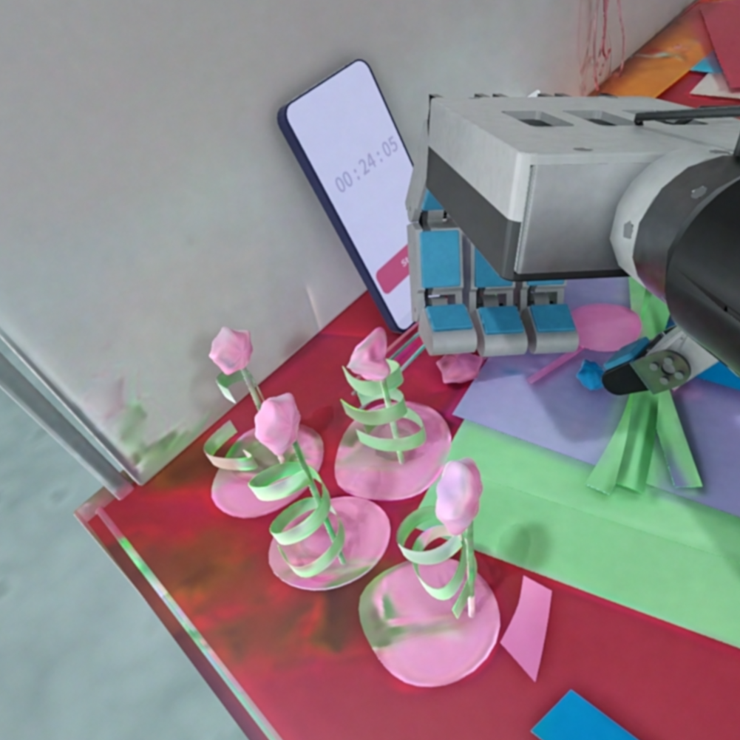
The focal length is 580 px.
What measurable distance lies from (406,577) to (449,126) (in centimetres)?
20.1

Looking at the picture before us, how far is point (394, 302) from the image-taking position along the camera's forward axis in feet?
1.256

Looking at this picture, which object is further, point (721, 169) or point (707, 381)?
point (707, 381)

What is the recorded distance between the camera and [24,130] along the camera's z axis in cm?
24.4

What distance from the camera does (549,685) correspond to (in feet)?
0.781

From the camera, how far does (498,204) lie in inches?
6.92

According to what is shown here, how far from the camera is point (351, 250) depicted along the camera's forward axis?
1.180 feet

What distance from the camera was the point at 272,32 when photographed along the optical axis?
0.307 metres

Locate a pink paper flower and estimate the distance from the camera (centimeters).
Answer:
(425,642), 25.7 centimeters

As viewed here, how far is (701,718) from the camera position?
22.0 centimetres

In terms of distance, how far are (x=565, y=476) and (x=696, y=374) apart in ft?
0.258

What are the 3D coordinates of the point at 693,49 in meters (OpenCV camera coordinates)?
(0.323, -0.320, 0.583)

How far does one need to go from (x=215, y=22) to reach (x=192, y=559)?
27.2 centimetres

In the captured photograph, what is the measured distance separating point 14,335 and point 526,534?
25.8 centimetres

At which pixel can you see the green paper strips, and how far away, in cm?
(625, 457), 29.1 cm

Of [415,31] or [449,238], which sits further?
[415,31]

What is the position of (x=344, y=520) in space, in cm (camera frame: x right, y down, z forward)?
(-1.3, 7.9, 30.7)

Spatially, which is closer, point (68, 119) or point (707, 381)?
point (68, 119)

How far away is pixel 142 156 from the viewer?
0.926 feet
